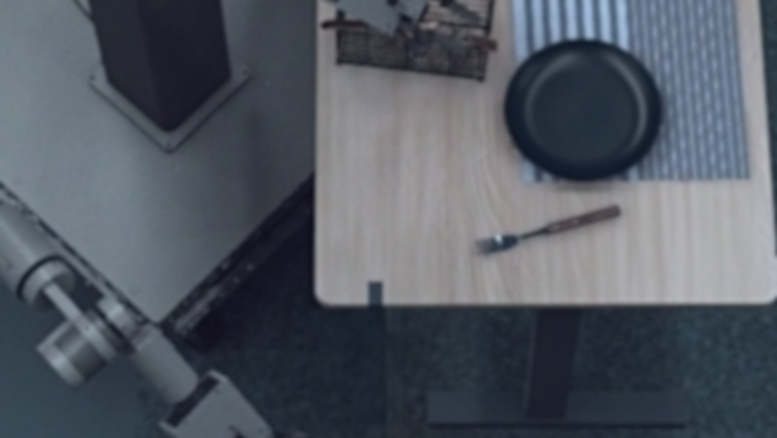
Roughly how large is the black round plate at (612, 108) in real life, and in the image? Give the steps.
Physical size ≈ 21.1 cm
Opposite edges: (502, 109), (662, 109)
Size in pixels = 662 − 502 = 160 px
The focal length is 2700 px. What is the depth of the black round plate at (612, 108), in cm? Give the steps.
Distance = focal length × physical size / size in pixels = 2700 × 21.1 / 160 = 356.1 cm
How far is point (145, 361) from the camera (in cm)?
307.0
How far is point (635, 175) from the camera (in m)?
3.569
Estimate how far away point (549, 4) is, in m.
3.685
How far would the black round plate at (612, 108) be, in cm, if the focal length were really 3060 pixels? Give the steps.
Distance = focal length × physical size / size in pixels = 3060 × 21.1 / 160 = 403.5 cm
